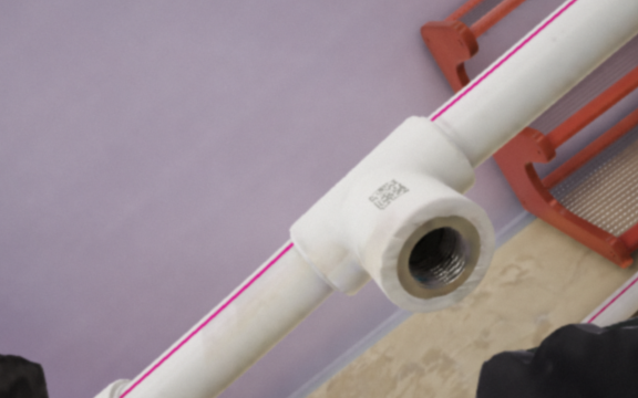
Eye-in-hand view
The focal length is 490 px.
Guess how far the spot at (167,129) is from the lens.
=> 583 mm
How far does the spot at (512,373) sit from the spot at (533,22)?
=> 650 mm
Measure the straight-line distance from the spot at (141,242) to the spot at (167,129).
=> 153 mm
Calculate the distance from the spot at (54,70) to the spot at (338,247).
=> 505 mm
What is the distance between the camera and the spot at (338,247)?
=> 161 mm
